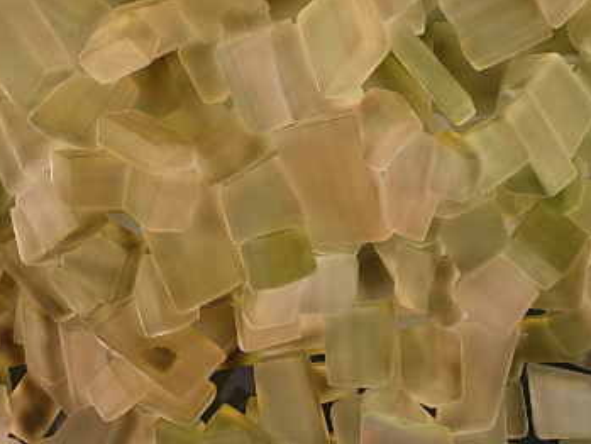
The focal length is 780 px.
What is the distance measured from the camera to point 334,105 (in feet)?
0.437

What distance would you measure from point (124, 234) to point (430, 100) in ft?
0.207

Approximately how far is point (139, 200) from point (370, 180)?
4.1 cm

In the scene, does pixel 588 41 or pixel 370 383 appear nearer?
pixel 588 41

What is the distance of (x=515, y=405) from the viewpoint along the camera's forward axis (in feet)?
0.521

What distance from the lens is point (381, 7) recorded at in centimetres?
12.6

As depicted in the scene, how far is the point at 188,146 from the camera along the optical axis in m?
0.137

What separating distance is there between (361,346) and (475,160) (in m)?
0.048

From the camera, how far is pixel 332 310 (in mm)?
149

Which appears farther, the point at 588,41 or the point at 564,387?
the point at 564,387

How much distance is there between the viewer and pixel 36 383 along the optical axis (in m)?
0.178

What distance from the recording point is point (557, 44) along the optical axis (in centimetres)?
14.6

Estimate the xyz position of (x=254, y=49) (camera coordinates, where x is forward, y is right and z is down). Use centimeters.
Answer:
(13.3, -0.7, -2.9)

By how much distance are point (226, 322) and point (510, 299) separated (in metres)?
0.059

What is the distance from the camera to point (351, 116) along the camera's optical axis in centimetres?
13.0

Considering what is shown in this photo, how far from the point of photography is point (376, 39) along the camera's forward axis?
12.5cm

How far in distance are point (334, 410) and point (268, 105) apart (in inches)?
2.66

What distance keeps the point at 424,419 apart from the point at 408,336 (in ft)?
0.055

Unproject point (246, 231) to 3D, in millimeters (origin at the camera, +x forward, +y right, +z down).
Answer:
(141, -9, 2)

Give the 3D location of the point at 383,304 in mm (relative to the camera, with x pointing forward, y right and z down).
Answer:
(154, 18, 16)
